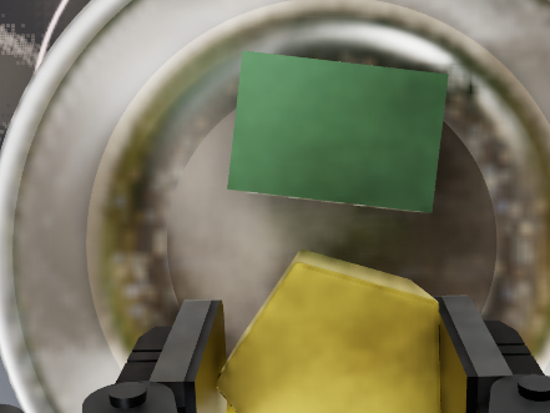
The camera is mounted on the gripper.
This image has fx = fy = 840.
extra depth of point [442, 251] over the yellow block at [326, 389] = 53 mm
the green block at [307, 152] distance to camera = 158 mm
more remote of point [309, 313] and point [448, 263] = Point [448, 263]
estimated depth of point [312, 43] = 195 mm
